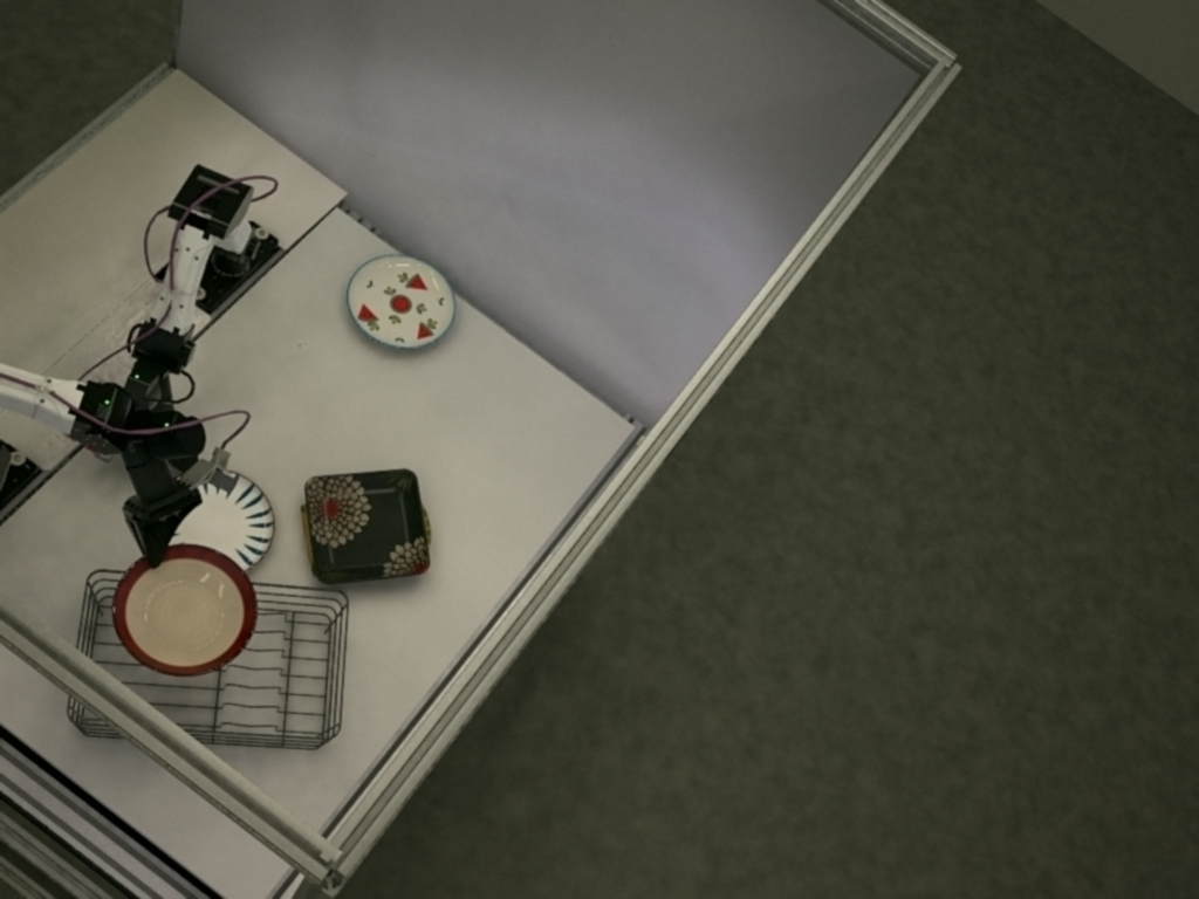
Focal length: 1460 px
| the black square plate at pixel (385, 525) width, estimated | 0.2 m |
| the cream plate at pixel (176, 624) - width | 0.2 m |
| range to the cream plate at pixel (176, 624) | 2.1 m |
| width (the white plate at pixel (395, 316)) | 0.2 m |
